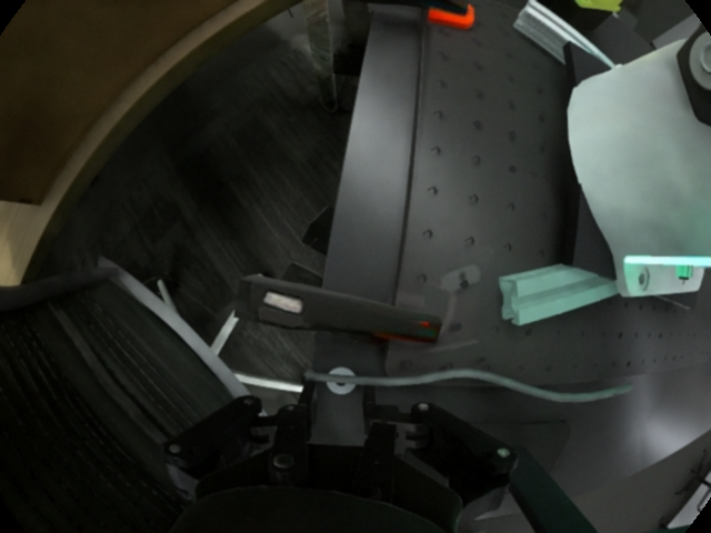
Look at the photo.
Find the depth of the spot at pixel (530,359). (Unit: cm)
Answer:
16.4cm
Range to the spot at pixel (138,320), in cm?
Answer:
39.9cm
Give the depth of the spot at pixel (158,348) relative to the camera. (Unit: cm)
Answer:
39.5cm
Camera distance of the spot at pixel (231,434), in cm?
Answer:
10.2cm
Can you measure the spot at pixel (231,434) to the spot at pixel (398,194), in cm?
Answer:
15.8cm
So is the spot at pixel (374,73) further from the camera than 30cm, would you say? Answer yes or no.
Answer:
no
